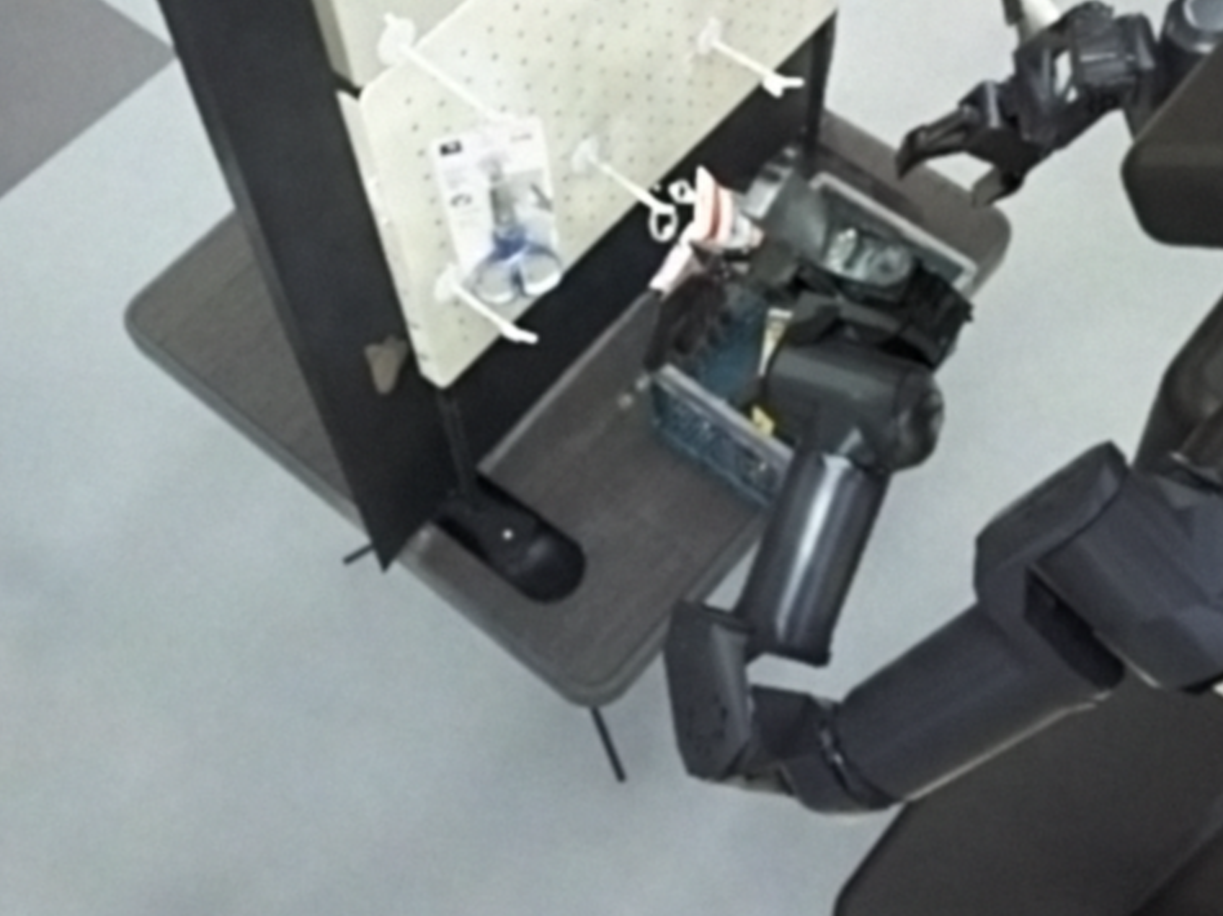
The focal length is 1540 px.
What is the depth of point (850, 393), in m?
1.106
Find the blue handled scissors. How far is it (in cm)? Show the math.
Position in the image: (491, 189)
Opposite edges: (446, 214), (551, 193)
Apparent size = sqrt((551 - 446)^2 + (214 - 193)^2) = 107 px
Real size: about 7.9 cm
Distance from the camera = focal length * real size / apparent size = 1540 * 7.9 / 107 = 113.7 cm
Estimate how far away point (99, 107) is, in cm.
297.2
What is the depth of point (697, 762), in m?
1.084
